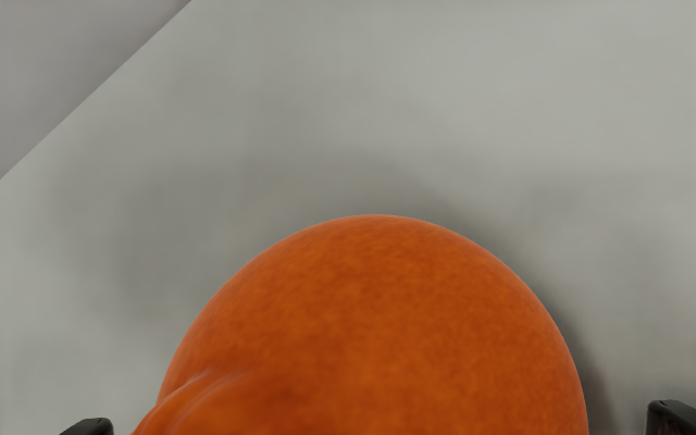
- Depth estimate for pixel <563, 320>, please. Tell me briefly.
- That's 137 millimeters.
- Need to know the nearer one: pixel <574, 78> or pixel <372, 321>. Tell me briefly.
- The closer one is pixel <372, 321>.
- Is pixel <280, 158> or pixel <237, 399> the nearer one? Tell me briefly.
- Pixel <237, 399>.
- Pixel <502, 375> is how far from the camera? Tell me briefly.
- Roughly 92 millimeters.
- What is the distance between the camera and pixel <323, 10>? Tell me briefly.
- Roughly 178 millimeters.
